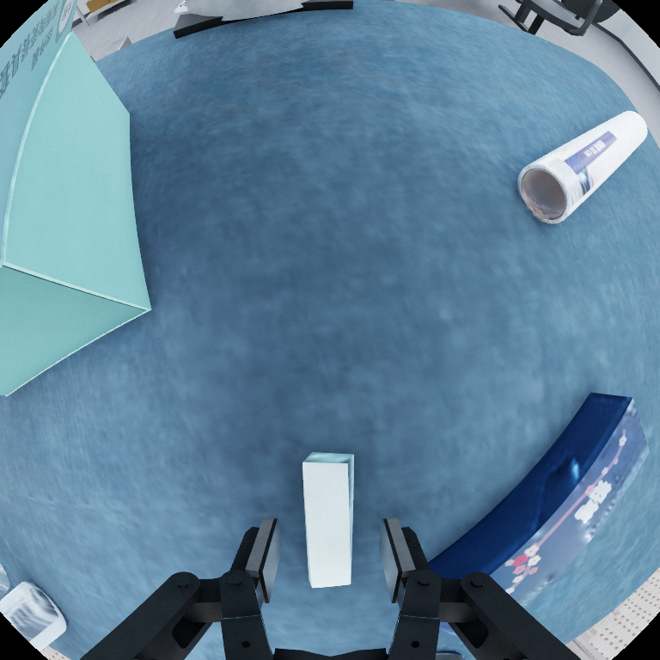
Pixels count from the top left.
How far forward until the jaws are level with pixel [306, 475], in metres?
around 0.009 m
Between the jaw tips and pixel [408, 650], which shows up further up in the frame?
the jaw tips
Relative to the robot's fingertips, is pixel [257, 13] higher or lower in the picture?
higher
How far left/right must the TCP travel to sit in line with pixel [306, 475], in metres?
left by 0.011 m
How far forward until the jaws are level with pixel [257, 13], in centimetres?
around 5.7 cm
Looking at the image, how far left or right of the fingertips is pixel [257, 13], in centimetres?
left by 6.5 cm
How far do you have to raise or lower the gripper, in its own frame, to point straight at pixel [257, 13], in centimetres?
up by 37.4 cm
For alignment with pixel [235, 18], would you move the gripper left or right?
left
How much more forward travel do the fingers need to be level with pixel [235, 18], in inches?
around 2.3 in
